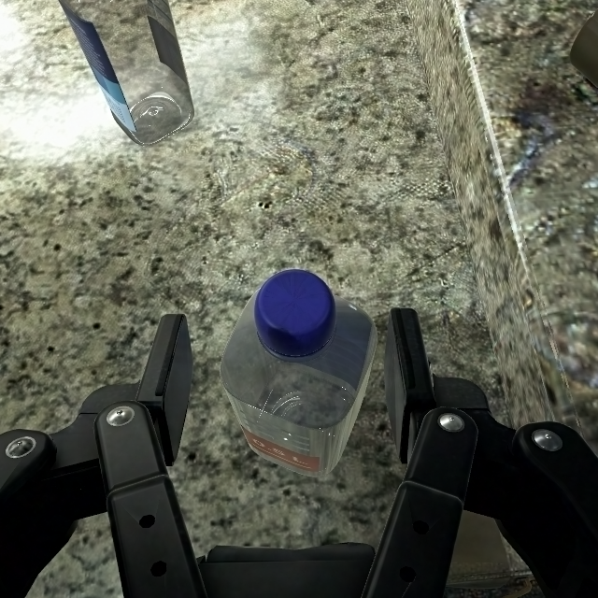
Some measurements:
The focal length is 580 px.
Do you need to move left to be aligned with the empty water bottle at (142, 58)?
yes
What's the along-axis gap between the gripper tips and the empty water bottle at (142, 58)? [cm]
28.7 cm
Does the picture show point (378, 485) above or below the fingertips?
below
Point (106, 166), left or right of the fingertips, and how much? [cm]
15.1 cm left
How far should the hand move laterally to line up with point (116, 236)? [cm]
13.5 cm left
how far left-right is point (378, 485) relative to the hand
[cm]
5.1 cm right
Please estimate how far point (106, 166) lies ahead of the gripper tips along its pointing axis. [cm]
30.9 cm
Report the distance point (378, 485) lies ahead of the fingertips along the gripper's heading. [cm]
9.4 cm
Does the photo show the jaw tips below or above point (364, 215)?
below
